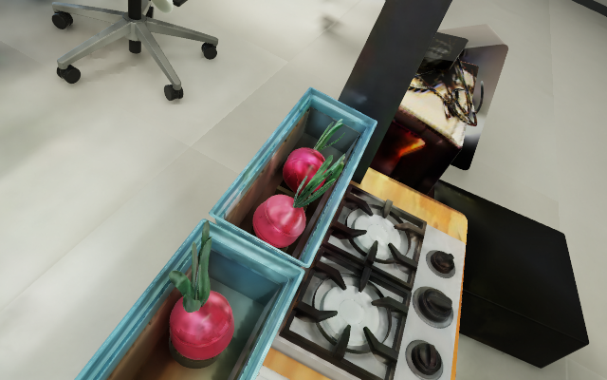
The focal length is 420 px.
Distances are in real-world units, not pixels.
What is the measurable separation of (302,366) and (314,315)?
0.057 m

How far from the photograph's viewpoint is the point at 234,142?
1.524m

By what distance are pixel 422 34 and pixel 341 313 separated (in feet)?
1.180

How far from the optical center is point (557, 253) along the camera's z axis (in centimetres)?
133.0

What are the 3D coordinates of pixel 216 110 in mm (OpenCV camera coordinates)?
(-338, -308, 1617)

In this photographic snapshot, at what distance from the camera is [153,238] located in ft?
3.842

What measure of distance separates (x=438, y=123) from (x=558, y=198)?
1.170 meters

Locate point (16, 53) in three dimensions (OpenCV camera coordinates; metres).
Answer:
(-1.042, -0.494, 1.509)

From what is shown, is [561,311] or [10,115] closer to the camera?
[561,311]

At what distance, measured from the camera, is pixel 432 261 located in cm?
61.0

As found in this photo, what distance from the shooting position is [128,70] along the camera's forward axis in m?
1.625

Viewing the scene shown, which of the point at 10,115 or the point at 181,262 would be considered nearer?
the point at 181,262

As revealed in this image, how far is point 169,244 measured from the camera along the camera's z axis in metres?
1.173

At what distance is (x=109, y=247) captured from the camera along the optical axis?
3.665 ft

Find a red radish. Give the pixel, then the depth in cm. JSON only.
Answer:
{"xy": [202, 331], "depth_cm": 30.4}

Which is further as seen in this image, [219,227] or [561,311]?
[561,311]

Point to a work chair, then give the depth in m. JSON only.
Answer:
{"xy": [137, 28], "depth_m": 1.566}

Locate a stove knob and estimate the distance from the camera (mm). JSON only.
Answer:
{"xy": [437, 260], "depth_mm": 604}

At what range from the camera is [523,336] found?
117.2 centimetres

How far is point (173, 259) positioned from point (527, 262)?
1228 mm
